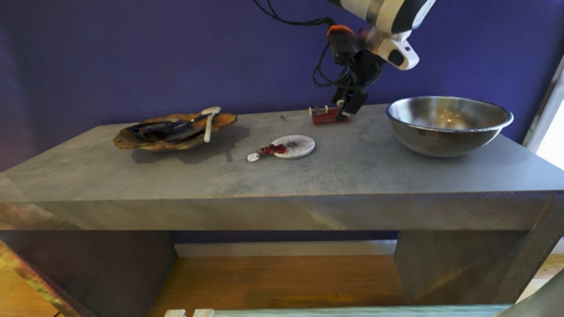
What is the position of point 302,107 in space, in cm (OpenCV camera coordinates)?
(6.8, -17.4, 77.9)

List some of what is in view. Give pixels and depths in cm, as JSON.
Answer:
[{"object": "red trinket", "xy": [249, 158], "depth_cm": 50.7}, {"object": "white coaster", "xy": [305, 145], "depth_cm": 52.1}, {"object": "steel mixing bowl", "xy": [423, 118], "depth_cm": 52.4}]

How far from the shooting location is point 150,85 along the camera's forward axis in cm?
77.9

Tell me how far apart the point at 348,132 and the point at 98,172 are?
60.4 cm

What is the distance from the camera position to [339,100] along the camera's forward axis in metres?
0.632

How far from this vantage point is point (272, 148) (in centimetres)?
51.3

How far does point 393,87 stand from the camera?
72.6 cm

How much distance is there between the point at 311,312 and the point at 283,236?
3.219 feet

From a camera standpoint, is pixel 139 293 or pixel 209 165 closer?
pixel 209 165

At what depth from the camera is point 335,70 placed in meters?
0.713

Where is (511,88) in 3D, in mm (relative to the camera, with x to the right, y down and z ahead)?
(700, -213, 703)

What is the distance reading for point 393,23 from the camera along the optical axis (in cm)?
35.3

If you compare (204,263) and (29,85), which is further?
(204,263)

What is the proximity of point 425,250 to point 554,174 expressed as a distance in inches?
18.73

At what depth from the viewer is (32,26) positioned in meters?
0.711

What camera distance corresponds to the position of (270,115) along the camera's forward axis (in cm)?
75.5

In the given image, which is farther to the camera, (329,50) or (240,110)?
(240,110)
